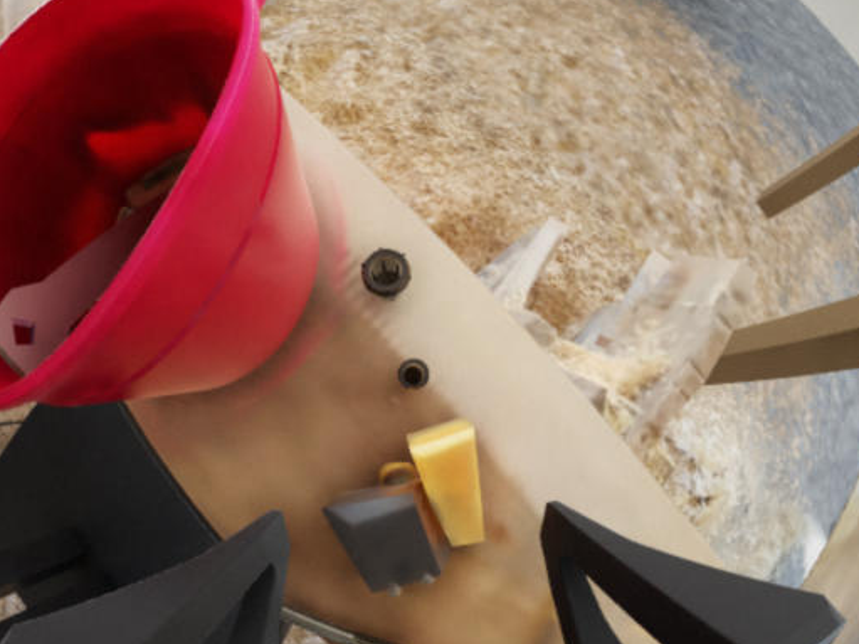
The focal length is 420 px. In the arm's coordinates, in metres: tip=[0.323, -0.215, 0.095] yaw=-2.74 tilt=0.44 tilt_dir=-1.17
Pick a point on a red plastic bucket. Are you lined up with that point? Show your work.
Red plastic bucket: pixel (189, 31)
Going straight down, the gripper lands at: (414, 516)
Offset right in the image ≈ -0.065 m
Offset up in the image ≈ 0.138 m
Image right, in the arm's axes = (cos(yaw), sin(yaw)) = (cos(-2.74), sin(-2.74)) = (-0.920, -0.391)
Image up, in the arm's axes = (-sin(yaw), cos(yaw)) = (0.391, -0.920)
Move = offset right × image right + offset up × image up = -0.065 × (-0.920, -0.391) + 0.138 × (0.391, -0.920) = (0.114, -0.102) m
Target = tip + move = (0.323, -0.215) + (0.114, -0.102) = (0.437, -0.317) m
Distance to move = √(0.114² + (-0.102)²) = 0.153 m
Lined up (within 0.02 m)? 0.153 ≥ 0.02, so no
